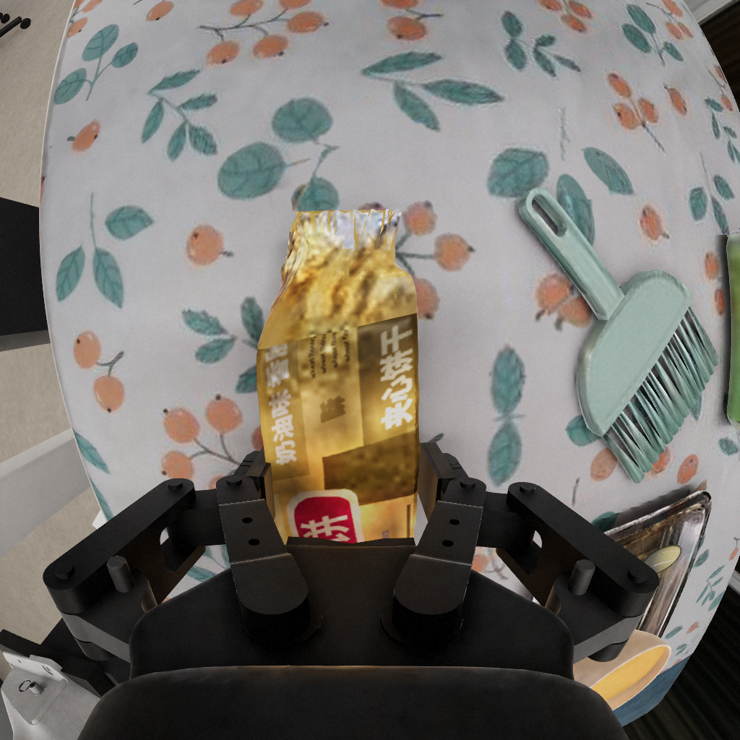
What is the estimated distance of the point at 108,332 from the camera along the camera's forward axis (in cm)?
17.2

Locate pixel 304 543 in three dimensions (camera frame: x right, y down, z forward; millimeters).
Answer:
(-16, 42, 80)

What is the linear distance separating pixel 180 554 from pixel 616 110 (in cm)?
32.7

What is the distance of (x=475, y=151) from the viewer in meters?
0.166

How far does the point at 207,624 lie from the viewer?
5.0cm

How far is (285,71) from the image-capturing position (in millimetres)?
153

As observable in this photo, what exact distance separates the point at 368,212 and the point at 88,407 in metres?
0.196

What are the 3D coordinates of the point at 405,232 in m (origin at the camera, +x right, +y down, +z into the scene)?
(0.018, -0.068, 0.172)

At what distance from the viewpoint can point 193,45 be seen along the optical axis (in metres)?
0.145

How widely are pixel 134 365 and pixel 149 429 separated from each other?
38 mm

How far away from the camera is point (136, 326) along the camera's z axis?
0.172m

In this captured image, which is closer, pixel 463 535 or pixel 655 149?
pixel 463 535

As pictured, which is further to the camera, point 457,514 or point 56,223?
point 56,223

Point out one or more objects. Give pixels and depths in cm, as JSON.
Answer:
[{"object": "green brush", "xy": [631, 320], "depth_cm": 17.2}, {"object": "gold biscuit package", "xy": [355, 439], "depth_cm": 12.1}]

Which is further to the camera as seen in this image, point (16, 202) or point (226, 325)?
point (16, 202)

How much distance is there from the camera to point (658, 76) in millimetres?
156

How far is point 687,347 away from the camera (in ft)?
0.604

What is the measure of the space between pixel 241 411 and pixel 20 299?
0.298 meters
